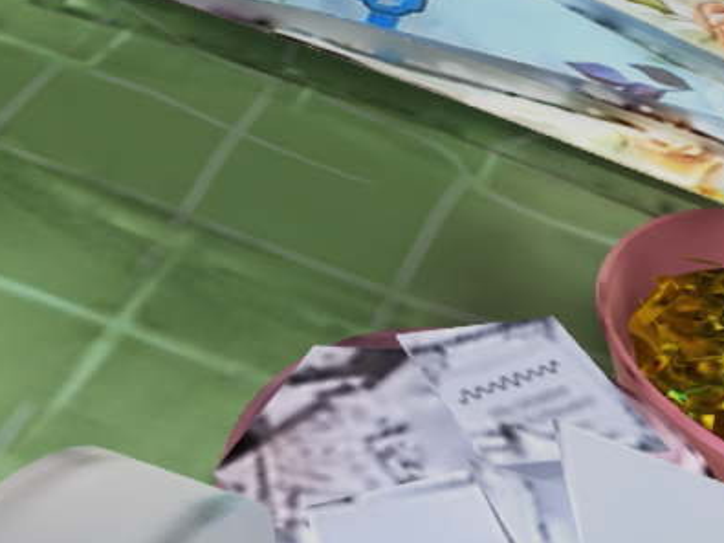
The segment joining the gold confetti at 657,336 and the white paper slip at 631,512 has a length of 71 millimeters.
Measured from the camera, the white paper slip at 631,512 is 189 millimeters away.
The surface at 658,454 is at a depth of 216 millimeters.
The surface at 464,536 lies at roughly 182 millimeters from the camera.
